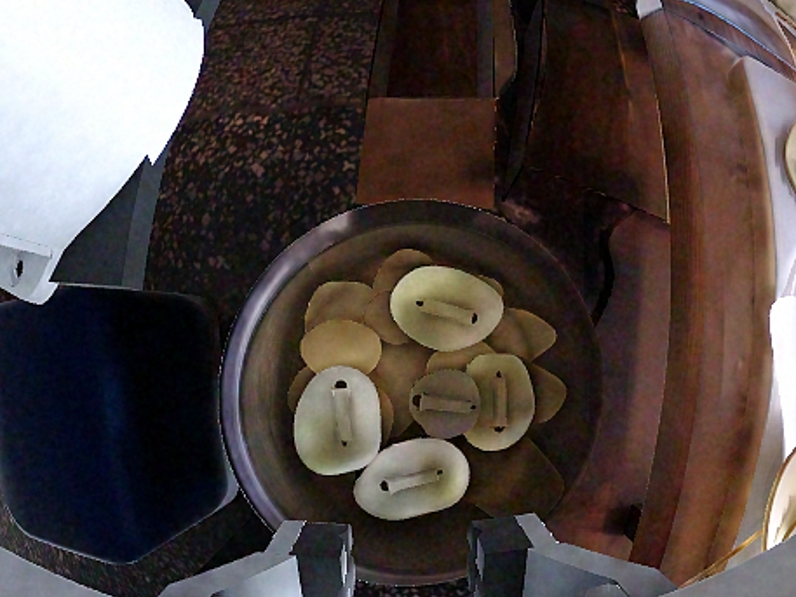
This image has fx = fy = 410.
- distance from fingertips to the pale oval slice located at (342, 422): 21 cm.
- distance from fingertips to the surface at (321, 310): 24 cm.
- hand lateral shift for the surface at (763, 305): 16 cm right.
- fingertip approach distance the surface at (763, 305): 4 cm.
- left-right and up-down from the tool axis to the surface at (188, 16): 9 cm left / 18 cm up.
- the surface at (188, 16) ahead of fingertips along the gripper's axis: 4 cm.
